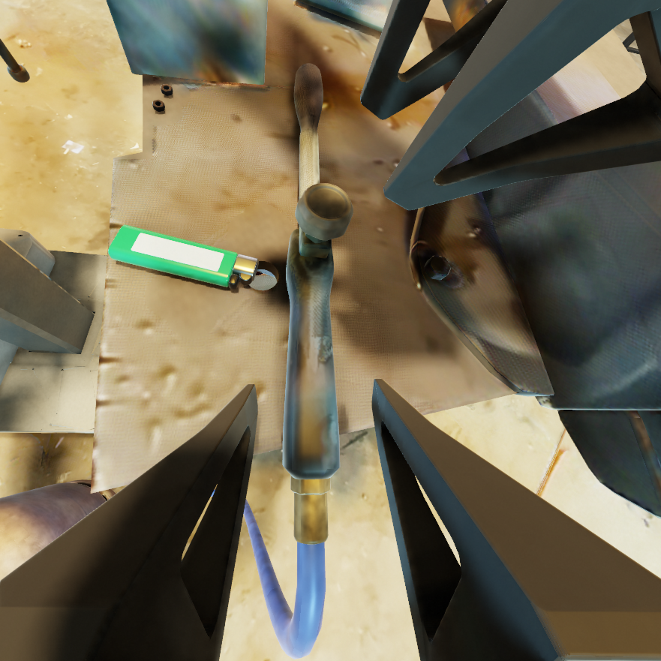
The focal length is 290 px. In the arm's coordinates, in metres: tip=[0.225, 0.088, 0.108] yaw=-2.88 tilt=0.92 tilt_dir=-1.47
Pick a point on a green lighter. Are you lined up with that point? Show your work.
Green lighter: at (185, 263)
Spot straight below the gripper: (304, 399)
Offset right in the image ≈ -0.066 m
Offset up in the image ≈ 0.075 m
Image right, in the arm's axes = (cos(yaw), sin(yaw)) = (cos(-2.88), sin(-2.88)) = (-0.966, -0.259)
Image up, in the arm's axes = (-sin(yaw), cos(yaw)) = (0.259, -0.966)
Move = offset right × image right + offset up × image up = -0.066 × (-0.966, -0.259) + 0.075 × (0.259, -0.966) = (0.083, -0.055) m
New position = tip + move = (0.225, 0.088) + (0.083, -0.055) = (0.308, 0.033) m
Length of the move = √(0.083² + (-0.055)²) = 0.100 m
Lined up (within 0.02 m)? 0.100 ≥ 0.02, so no
